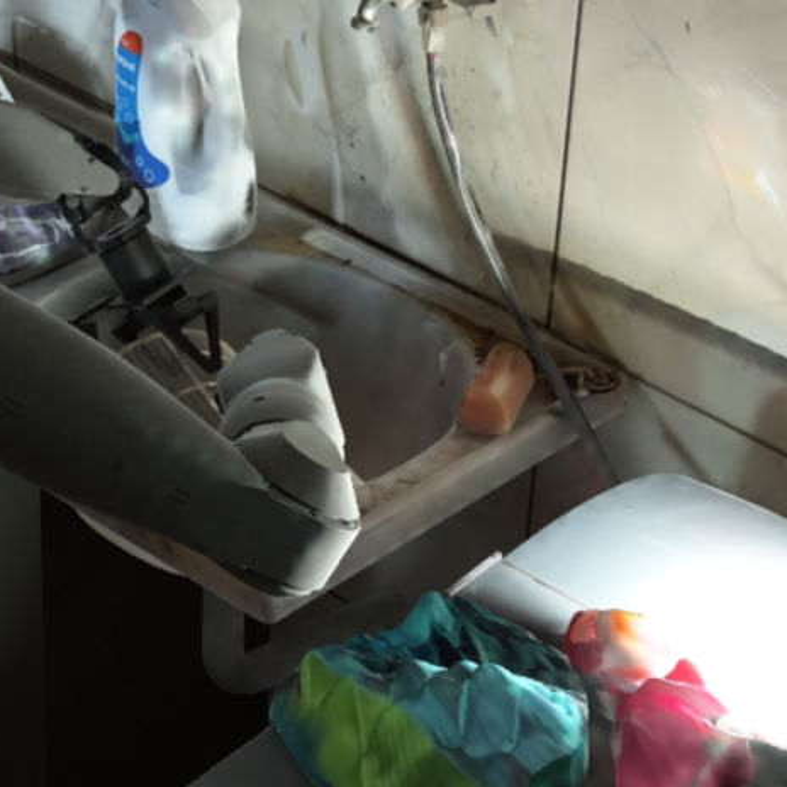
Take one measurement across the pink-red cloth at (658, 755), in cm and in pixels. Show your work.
Physical size ≈ 11.3 cm
Opposite edges: (615, 782), (732, 710)
Apparent size = √((732 - 615)² + (782 - 710)²) = 137 px
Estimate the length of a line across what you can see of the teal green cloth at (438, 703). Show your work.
Physical size ≈ 25.0 cm
Opposite edges: (271, 703), (586, 703)
Apparent size = 586 - 271 = 315 px
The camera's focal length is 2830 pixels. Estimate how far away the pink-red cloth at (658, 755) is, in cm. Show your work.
Distance from the camera = focal length × physical size / apparent size = 2830 × 11.3 / 137 = 233.4 cm
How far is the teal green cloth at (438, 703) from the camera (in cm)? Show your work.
Distance from the camera = focal length × physical size / apparent size = 2830 × 25.0 / 315 = 224.6 cm
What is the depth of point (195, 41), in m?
2.850
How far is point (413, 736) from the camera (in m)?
2.170
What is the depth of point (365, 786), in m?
2.166
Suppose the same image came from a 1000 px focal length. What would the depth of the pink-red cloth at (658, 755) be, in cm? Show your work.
Distance from the camera = focal length × physical size / apparent size = 1000 × 11.3 / 137 = 82.5 cm
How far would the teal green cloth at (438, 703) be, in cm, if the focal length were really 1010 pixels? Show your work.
Distance from the camera = focal length × physical size / apparent size = 1010 × 25.0 / 315 = 80.2 cm
